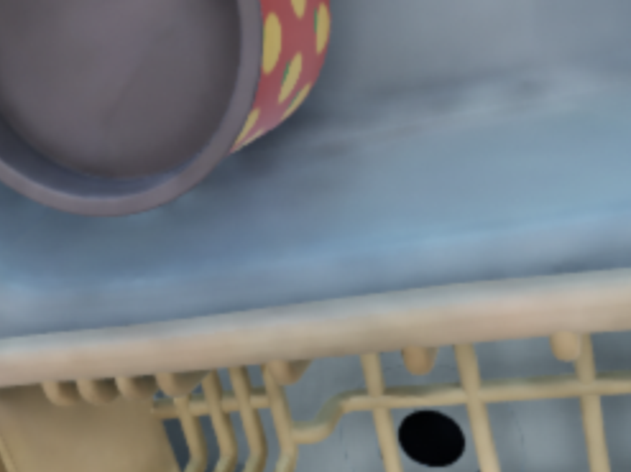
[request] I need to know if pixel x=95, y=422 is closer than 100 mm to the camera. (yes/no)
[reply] No.
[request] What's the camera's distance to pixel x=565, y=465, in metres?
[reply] Close to 0.209 m.
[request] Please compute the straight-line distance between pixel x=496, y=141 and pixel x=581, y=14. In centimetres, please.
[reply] They're about 3.4 cm apart.
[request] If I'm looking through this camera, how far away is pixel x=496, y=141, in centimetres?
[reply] Roughly 16.9 cm from the viewpoint.
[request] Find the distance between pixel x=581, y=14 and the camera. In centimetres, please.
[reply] Estimated at 17.3 cm.
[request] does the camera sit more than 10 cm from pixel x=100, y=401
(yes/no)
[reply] Yes.
